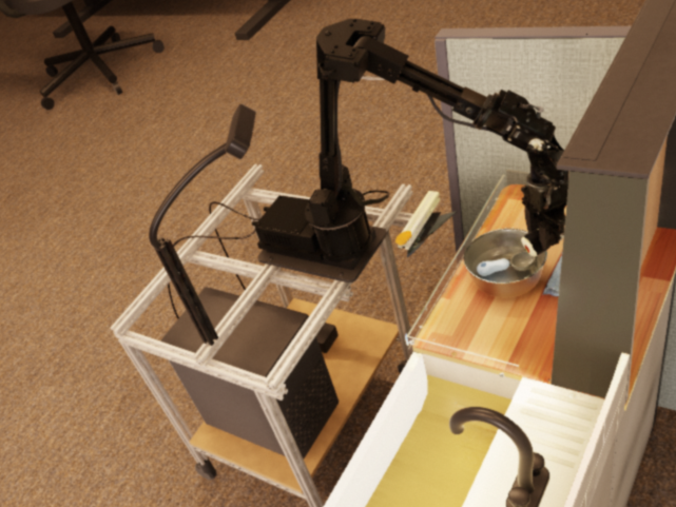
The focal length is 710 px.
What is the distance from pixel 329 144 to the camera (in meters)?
1.067

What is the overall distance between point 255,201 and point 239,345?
0.373 m

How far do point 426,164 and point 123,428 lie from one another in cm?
120.2

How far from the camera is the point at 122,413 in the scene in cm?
176.6

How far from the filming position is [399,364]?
5.418ft

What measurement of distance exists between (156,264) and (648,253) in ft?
4.923

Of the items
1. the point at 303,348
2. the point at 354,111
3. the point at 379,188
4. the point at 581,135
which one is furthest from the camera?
the point at 354,111

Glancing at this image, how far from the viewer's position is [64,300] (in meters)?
2.163

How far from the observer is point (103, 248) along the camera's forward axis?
232.5 cm

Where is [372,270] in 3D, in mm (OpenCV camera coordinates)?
(92, 47, 1966)

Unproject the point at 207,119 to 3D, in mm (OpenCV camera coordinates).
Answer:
(-518, -528, 2809)

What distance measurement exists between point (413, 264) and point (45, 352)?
1090 millimetres

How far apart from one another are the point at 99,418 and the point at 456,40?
4.098 ft

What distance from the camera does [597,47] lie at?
110.3cm

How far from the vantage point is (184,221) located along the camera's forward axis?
2.333 meters

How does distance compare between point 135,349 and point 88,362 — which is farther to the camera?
point 88,362

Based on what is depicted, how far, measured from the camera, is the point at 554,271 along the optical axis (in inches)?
43.34

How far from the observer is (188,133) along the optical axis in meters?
2.765

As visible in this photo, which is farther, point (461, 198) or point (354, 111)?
point (354, 111)

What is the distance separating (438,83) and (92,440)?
1280mm

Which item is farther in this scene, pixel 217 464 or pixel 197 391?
pixel 217 464

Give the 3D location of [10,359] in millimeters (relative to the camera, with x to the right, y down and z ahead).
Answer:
(-973, 315, 2012)

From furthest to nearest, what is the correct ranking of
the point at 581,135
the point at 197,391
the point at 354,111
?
the point at 354,111
the point at 197,391
the point at 581,135
